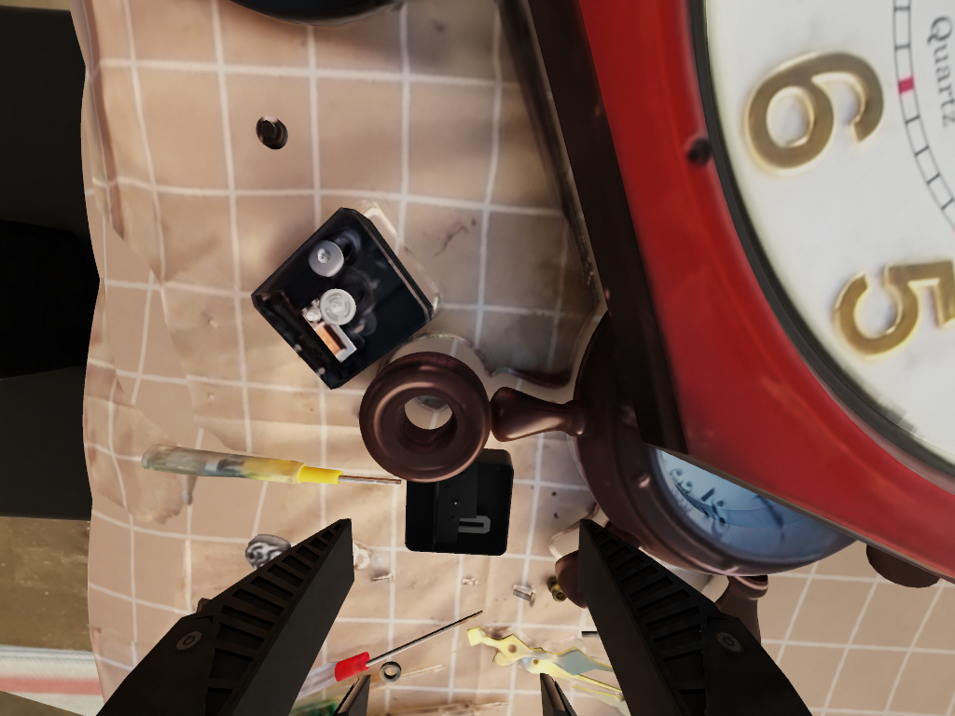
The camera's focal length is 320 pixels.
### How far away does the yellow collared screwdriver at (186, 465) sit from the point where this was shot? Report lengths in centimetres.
16.9 cm

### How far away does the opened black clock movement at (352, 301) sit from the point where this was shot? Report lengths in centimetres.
14.4 cm

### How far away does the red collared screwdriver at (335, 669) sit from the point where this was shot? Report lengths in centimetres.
19.6 cm

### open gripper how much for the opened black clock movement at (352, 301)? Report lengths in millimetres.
63 mm

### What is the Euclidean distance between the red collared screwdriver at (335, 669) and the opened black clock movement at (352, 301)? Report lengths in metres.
0.223 m

